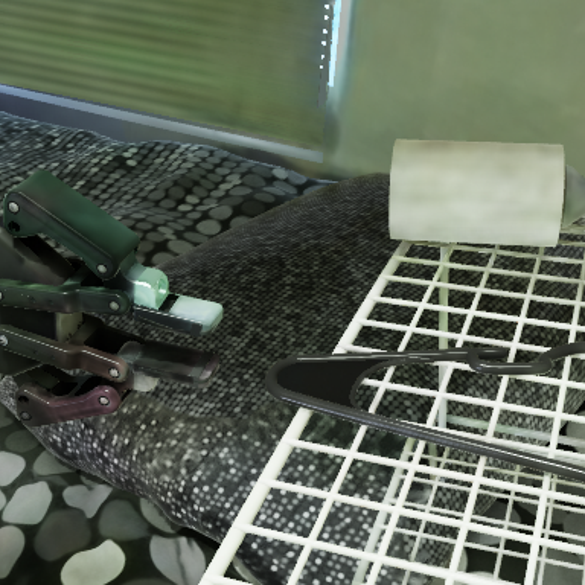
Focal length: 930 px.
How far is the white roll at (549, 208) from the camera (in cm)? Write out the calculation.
Physical size: about 6.0 cm
Edge pixels: (548, 246), (552, 144)
Size in the image = sqrt((552 - 548)^2 + (246 - 144)^2) = 102 px
Depth = focal length * physical size / size in the image = 930 * 6.0 / 102 = 54.7 cm
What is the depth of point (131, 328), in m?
0.869
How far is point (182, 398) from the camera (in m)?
0.804
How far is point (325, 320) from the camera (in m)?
0.855
